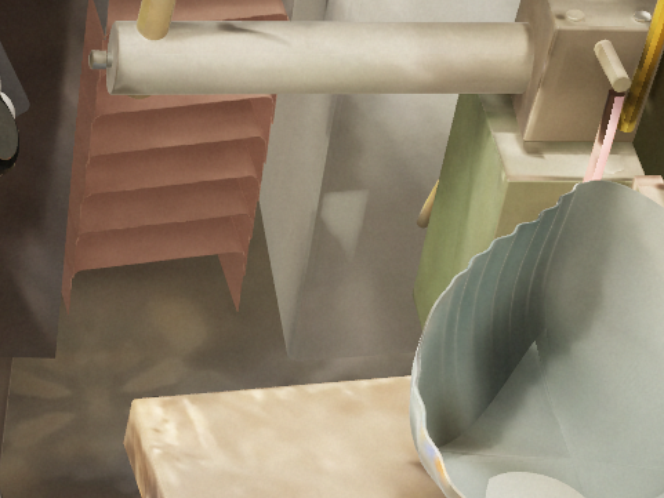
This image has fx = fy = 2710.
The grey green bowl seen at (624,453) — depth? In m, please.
2.01

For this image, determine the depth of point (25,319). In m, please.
2.80

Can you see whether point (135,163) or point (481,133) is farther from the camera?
point (135,163)

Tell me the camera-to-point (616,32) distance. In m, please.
2.28

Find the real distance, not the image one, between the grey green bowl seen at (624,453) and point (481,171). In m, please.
0.45

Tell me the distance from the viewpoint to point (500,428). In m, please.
1.99

